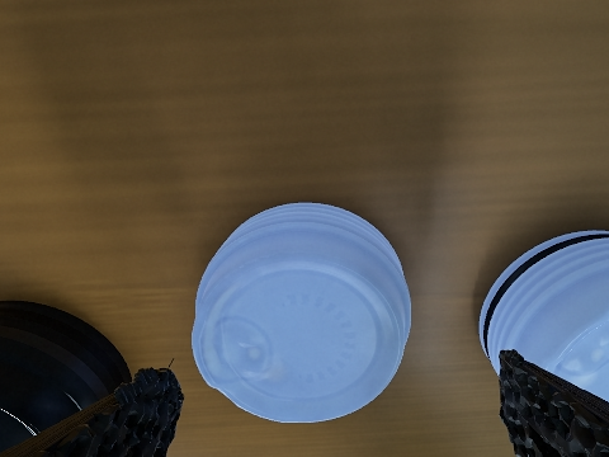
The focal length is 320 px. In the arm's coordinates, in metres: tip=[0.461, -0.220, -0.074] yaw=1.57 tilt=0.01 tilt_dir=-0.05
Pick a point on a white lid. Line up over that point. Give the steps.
White lid: pixel (492, 324)
Where the gripper would land: (338, 332)
Error right in the image ~ 0.063 m
Error up in the image ~ -0.012 m (measured parallel to the ground, though from here the point appears above the landing spot)
Image right, in the arm's axes = (cos(yaw), sin(yaw)) = (cos(1.57), sin(1.57)) = (0.001, 1.000)
Image up, in the arm's axes = (-sin(yaw), cos(yaw)) = (-1.000, 0.001)
Move = error right * image right + error up * image up = 0.063 * (0.001, 1.000) + (-0.012) * (-1.000, 0.001) = (0.012, 0.063) m
Goal = tip + move = (0.461, -0.220) + (0.012, 0.063) = (0.473, -0.157) m
Length of the move = sqrt(0.012**2 + 0.063**2) = 0.064 m
Lined up before the move (within 0.02 m)? 0.064 >= 0.02, so no
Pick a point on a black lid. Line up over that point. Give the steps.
Black lid: pixel (51, 348)
Where the gripper would land: (338, 332)
Error right in the image ~ -0.113 m
Error up in the image ~ -0.012 m
Image right, in the arm's axes = (cos(yaw), sin(yaw)) = (cos(1.57), sin(1.57)) = (0.001, 1.000)
Image up, in the arm's axes = (-sin(yaw), cos(yaw)) = (-1.000, 0.001)
Move = error right * image right + error up * image up = -0.113 * (0.001, 1.000) + (-0.012) * (-1.000, 0.001) = (0.012, -0.113) m
Goal = tip + move = (0.461, -0.220) + (0.012, -0.113) = (0.473, -0.333) m
Length of the move = sqrt(0.012**2 + (-0.113)**2) = 0.114 m
Lined up before the move (within 0.02 m)? 0.114 >= 0.02, so no
